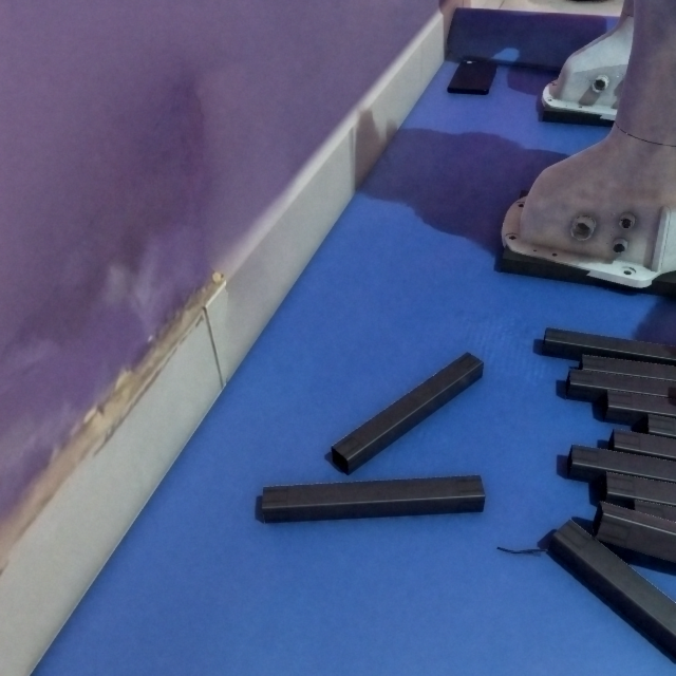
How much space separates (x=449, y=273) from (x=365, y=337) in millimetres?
149

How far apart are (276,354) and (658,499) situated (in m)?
0.361

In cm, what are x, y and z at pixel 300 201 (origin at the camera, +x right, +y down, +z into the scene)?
(-4.2, -15.5, 70.1)

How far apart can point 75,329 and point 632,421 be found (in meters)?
0.448

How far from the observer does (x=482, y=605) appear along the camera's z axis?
423 millimetres

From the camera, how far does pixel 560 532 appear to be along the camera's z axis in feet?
1.438

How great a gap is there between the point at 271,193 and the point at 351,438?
281mm

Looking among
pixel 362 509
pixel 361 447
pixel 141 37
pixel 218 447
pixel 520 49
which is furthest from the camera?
pixel 520 49

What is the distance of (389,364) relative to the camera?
2.001 ft

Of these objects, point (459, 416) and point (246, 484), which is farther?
point (459, 416)

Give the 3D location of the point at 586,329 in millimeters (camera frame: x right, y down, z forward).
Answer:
(255, -9, 636)

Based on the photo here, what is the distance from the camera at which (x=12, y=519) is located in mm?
374

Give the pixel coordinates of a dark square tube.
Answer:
(426, 502)

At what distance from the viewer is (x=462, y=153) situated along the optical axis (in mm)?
967

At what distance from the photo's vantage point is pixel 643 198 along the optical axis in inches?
24.85

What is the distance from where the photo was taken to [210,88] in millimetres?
501

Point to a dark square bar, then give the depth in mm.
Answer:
[586,470], 484 mm

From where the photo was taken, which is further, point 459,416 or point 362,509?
point 459,416

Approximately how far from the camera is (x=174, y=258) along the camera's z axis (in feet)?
1.627
